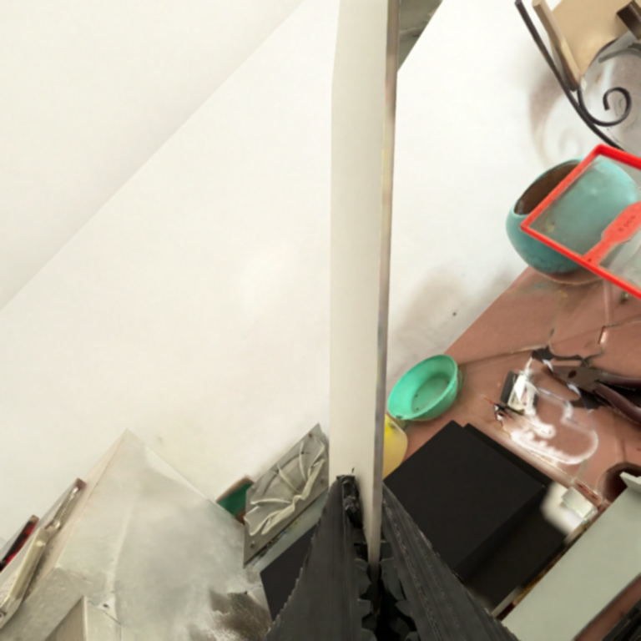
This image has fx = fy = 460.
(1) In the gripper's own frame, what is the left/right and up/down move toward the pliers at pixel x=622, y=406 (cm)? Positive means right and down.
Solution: [27.7, 18.4]
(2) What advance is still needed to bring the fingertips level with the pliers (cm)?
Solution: 29.2
